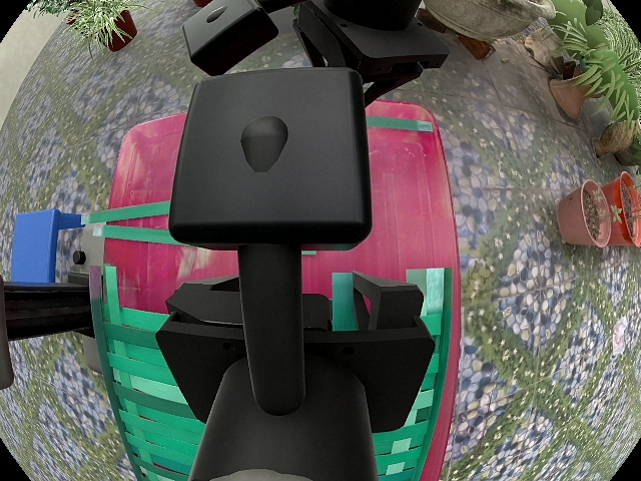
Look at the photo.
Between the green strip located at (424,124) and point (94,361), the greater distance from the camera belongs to point (94,361).
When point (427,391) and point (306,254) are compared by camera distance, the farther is point (306,254).
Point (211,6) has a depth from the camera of 0.09 metres.
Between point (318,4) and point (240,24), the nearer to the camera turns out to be point (240,24).
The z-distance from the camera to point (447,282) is 0.18 metres.
